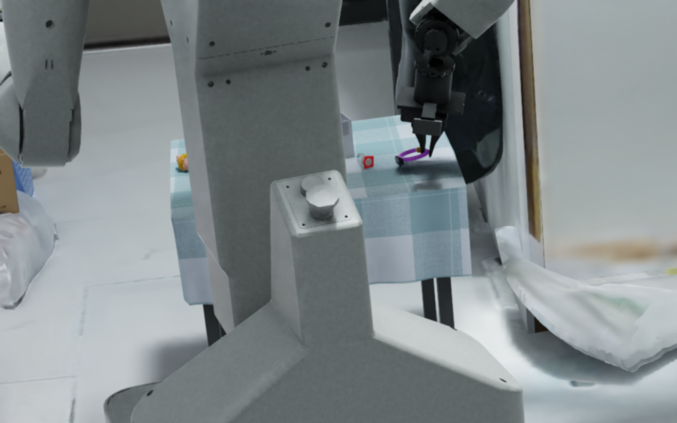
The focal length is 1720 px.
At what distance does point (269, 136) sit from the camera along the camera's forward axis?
220.9 centimetres

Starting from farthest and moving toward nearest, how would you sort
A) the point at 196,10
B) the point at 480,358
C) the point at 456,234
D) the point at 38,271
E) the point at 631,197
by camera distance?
the point at 38,271 → the point at 631,197 → the point at 456,234 → the point at 480,358 → the point at 196,10

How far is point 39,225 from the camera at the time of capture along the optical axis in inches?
146.66

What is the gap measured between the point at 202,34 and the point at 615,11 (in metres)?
1.097

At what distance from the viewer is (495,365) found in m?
2.241

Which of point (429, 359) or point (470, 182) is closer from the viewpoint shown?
point (429, 359)

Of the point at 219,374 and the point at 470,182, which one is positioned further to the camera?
the point at 470,182

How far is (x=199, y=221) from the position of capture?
233.4 cm

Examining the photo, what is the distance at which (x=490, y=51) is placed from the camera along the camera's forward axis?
3147 mm

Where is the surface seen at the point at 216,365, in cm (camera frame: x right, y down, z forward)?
(-15.5, 19.6, 217.3)

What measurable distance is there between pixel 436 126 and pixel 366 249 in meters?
0.229

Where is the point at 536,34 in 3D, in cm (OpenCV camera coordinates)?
(34.3, -30.8, 297.4)

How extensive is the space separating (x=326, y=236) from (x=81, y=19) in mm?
410

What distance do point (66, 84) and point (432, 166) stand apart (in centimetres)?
79.9

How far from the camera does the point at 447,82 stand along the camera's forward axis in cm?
265.0

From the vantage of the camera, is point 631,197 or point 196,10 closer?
point 196,10

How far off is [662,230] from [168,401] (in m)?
1.245

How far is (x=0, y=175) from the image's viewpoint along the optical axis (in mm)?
3612

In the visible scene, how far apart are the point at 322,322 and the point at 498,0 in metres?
0.700

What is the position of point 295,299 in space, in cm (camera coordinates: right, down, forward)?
(-5.1, 10.5, 205.5)

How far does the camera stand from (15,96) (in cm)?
214.8

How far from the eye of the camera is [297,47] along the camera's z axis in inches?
85.26

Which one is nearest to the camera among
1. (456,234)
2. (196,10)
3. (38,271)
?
(196,10)
